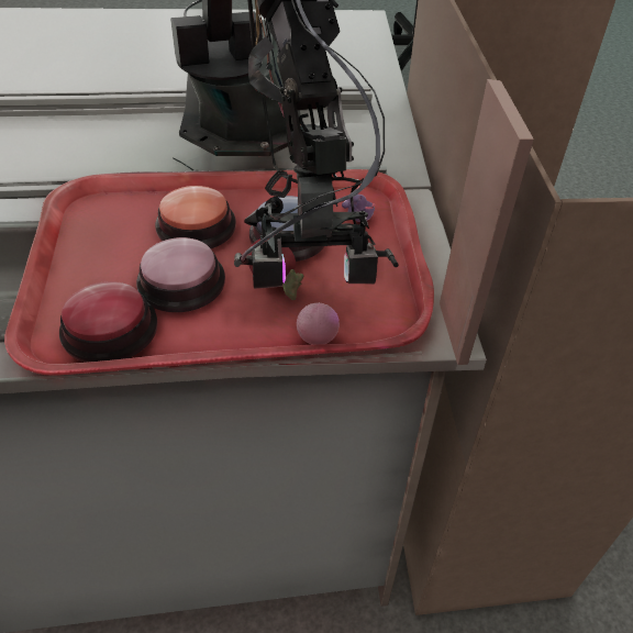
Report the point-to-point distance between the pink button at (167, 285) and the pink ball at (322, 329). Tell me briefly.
It comes to 162 millimetres.
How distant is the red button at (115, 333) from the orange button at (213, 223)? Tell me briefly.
I get 180 millimetres.
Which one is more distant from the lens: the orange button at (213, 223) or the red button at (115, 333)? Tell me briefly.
I'd go with the orange button.
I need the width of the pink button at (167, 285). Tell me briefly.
Maybe 87 millimetres.
